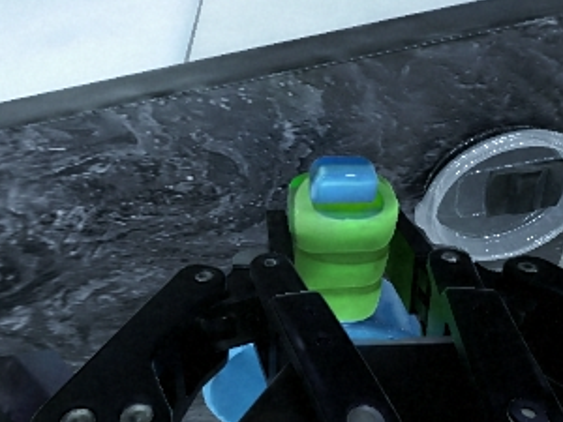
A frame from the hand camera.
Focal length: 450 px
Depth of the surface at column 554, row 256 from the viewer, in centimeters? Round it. 31 centimeters.
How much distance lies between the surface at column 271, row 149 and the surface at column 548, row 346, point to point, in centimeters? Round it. 15 centimeters.
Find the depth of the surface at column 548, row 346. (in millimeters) 132 millimeters.
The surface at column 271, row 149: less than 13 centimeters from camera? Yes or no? No.
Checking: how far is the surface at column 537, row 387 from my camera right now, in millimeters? 82 millimeters.
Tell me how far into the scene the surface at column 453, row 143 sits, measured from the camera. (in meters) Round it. 0.24 meters.
